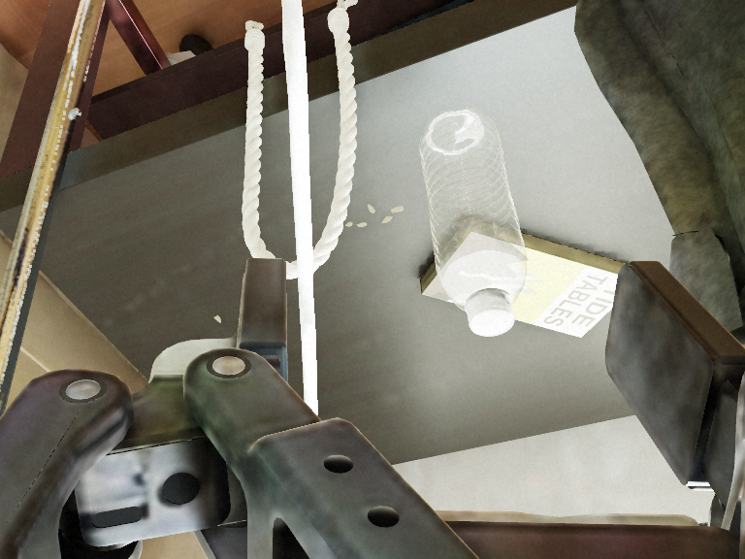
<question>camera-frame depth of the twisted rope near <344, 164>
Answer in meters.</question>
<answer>roughly 0.657 meters</answer>
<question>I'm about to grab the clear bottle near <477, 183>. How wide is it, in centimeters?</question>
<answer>roughly 5.9 centimeters</answer>
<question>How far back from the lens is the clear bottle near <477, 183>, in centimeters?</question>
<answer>roughly 64.9 centimeters</answer>
